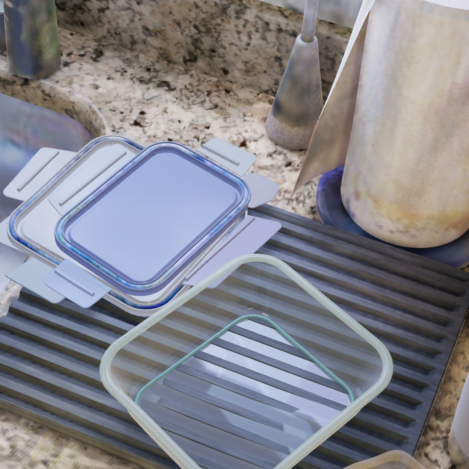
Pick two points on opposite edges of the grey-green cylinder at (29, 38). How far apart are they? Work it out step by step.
Real span ≈ 5.8 cm
Endpoints: (5, 40), (58, 36)
Span in the image = sqrt((58 - 5)^2 + (40 - 36)^2) = 53 px
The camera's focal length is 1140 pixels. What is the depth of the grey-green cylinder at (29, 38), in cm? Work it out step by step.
Depth = focal length * real span / span in the image = 1140 * 5.8 / 53 = 124.8 cm
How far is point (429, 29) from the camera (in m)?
0.937
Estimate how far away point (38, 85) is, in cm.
128.1
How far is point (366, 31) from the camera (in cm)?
102.6
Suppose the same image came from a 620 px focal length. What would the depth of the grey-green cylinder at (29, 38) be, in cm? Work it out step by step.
Depth = focal length * real span / span in the image = 620 * 5.8 / 53 = 67.8 cm
